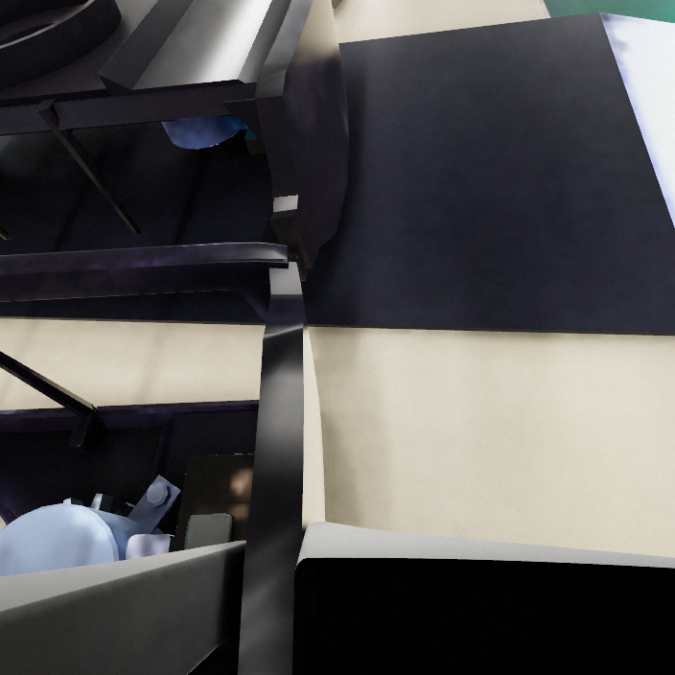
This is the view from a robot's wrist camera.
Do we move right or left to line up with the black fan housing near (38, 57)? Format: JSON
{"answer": "left"}
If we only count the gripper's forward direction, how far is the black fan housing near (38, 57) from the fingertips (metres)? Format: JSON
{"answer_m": 0.036}
